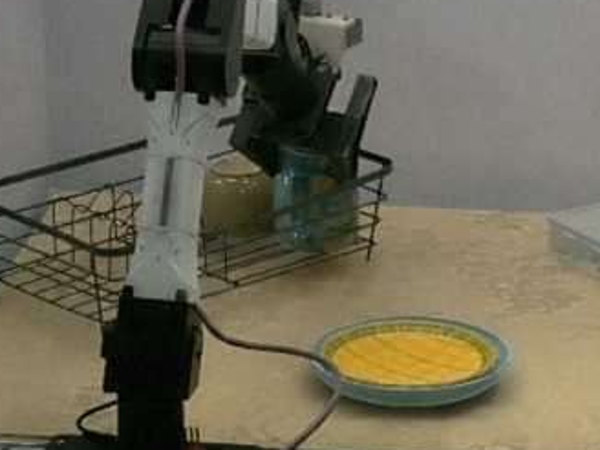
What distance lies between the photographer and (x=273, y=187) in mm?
3772

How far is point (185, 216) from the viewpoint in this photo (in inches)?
126.51

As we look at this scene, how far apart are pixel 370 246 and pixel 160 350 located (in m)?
0.587

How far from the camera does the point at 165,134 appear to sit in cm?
322.7

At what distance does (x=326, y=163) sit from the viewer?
3.673 metres

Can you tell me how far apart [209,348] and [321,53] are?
0.346 metres

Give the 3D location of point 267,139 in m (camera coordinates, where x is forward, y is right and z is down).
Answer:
(3.633, -0.033, -0.088)

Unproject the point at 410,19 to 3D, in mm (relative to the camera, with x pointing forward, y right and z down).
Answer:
(3891, 123, -229)

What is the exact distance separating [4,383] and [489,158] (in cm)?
73.6

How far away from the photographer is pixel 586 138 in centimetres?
390.3

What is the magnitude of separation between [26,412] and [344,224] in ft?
1.601

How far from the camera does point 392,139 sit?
394.2cm

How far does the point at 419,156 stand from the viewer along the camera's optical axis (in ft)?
12.935

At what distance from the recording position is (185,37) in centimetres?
324.1
